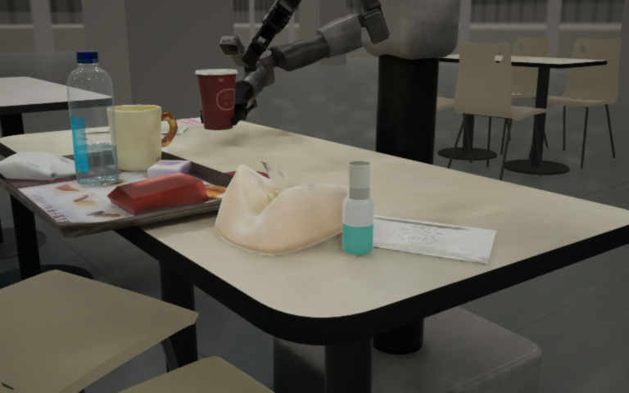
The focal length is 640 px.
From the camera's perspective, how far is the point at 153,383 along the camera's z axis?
102.0cm

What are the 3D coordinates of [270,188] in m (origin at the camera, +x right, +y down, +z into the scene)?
(-0.058, -0.010, 0.858)

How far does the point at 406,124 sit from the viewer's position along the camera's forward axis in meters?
1.364

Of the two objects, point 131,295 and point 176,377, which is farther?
point 131,295

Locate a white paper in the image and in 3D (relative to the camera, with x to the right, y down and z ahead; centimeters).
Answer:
[418,232], at (13.1, 4.5, 80.6)

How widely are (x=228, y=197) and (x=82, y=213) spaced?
0.209 m

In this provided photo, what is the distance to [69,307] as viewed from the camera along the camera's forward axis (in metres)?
1.302

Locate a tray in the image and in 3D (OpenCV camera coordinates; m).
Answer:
(132,221), at (-0.221, 0.030, 0.782)

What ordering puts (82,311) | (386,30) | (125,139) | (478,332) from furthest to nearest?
1. (478,332)
2. (82,311)
3. (125,139)
4. (386,30)

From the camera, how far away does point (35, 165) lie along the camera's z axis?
103.8cm

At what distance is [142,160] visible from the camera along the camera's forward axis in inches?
43.45

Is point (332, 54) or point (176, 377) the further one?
point (332, 54)

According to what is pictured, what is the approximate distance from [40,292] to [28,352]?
248 mm

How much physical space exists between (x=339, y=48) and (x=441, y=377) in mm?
824

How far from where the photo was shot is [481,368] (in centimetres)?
145.0

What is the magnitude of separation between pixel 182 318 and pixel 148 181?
1.416 feet

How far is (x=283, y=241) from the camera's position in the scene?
0.734 metres

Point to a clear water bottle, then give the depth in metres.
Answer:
[85, 88], 0.956 metres

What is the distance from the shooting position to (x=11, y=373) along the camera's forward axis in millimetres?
1087

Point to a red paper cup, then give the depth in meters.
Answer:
(214, 110), 1.360 meters

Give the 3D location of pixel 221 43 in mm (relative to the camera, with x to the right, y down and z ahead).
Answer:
(-205, -337, 1420)
